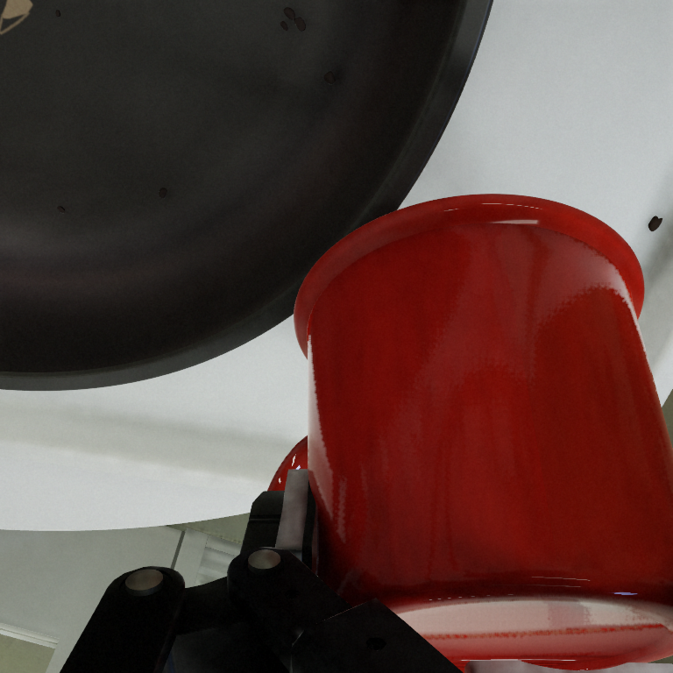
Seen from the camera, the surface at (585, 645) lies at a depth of 13.3cm.
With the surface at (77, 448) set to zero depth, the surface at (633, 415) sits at -18.9cm.
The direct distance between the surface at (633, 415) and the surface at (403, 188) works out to 9.1cm.
